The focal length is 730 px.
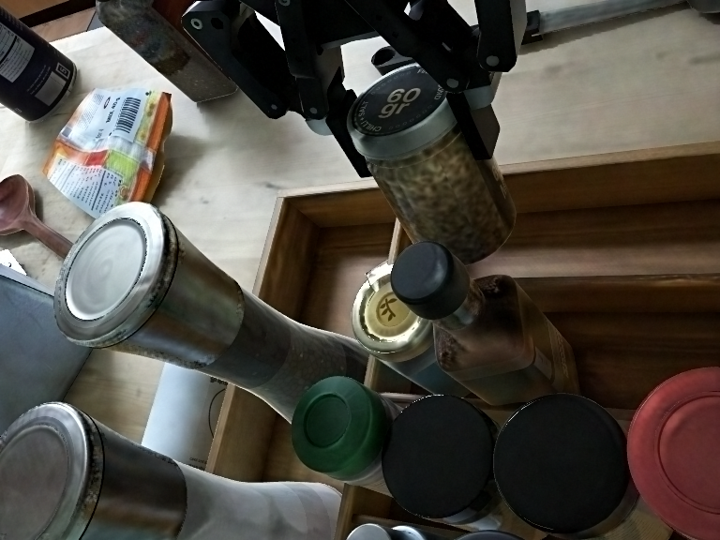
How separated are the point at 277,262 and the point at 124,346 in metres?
0.185

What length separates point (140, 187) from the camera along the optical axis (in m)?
0.628

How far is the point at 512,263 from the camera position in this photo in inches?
16.61

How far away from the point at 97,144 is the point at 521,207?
1.382 ft

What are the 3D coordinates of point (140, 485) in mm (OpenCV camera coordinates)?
(-85, 84, 282)

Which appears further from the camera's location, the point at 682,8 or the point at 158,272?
the point at 682,8

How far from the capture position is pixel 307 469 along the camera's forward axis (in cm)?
43.6

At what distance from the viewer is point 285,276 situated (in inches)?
18.75

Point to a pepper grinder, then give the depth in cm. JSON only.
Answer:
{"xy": [135, 297], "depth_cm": 28.1}

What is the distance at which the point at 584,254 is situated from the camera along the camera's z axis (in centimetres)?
40.1

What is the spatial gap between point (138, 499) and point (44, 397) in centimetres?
34.0

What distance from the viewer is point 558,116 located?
0.458 metres

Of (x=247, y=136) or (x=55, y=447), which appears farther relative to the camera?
(x=247, y=136)

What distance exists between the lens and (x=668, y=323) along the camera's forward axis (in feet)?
1.192

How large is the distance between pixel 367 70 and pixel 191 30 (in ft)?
0.920

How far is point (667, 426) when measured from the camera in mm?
234

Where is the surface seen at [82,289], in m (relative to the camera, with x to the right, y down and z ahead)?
(-0.115, 0.008, 0.301)

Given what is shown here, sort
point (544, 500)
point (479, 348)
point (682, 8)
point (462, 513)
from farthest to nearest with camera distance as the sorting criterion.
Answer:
point (682, 8)
point (479, 348)
point (462, 513)
point (544, 500)
